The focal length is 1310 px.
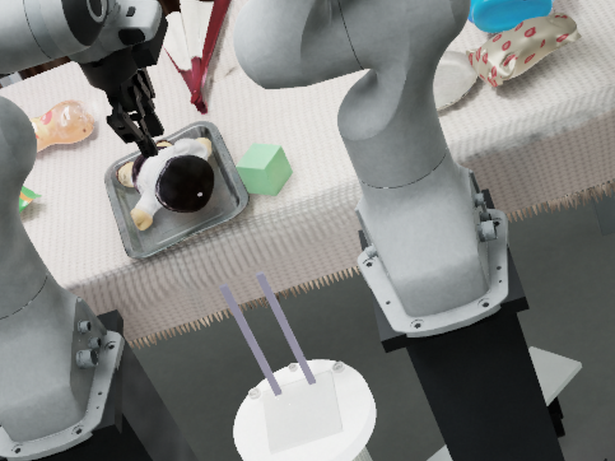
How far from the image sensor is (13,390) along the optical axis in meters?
1.539

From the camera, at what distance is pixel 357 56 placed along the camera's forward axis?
1.364m

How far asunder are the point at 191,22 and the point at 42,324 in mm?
785

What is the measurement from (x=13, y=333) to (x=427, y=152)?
53.2 centimetres

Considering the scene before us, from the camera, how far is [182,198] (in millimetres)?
1793

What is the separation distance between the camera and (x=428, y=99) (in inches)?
56.41

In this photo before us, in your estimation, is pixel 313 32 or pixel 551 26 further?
pixel 551 26

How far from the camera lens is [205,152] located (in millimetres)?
1842

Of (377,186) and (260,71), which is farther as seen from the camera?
(377,186)

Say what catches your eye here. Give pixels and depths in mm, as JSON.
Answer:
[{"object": "green cube", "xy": [268, 170], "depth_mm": 1773}, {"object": "drink bottle", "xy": [66, 127], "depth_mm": 2029}, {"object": "beige pouch", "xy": [506, 54], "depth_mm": 1769}, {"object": "plush doll", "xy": [157, 177], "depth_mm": 1825}]

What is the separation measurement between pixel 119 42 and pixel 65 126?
1.445 feet

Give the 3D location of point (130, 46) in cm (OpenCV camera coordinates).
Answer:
(-22.5, -23.4, 165.8)

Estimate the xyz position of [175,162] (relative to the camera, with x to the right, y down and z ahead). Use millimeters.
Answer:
(-183, -94, 1806)

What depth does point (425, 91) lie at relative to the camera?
1416 millimetres

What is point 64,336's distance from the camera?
5.130 feet

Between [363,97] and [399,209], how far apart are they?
138 mm

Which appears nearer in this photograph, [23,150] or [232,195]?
[23,150]

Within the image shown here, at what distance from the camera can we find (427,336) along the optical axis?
1501mm
